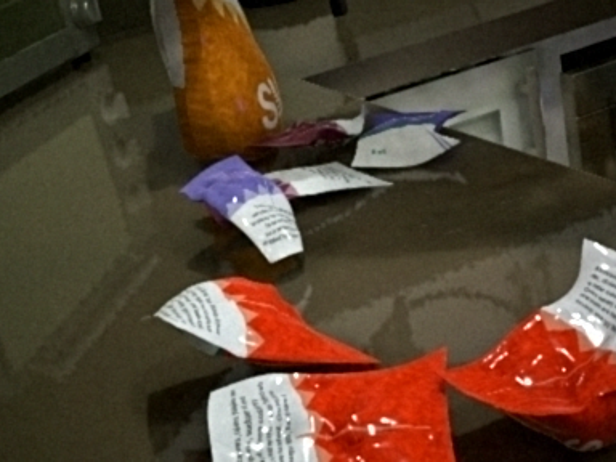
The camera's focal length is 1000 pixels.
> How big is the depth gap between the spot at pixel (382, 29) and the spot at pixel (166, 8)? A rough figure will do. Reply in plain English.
It's 45 centimeters farther away.
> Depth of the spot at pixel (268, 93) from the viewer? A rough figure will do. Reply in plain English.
Depth: 76 centimeters.
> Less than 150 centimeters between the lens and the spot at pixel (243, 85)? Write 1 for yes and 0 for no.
1
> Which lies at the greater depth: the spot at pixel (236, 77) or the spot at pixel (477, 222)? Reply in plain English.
The spot at pixel (236, 77) is further away.
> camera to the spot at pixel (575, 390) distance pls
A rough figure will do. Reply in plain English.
Roughly 35 centimeters.
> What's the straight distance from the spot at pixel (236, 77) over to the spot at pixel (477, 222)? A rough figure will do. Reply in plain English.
Best guess: 25 centimeters.
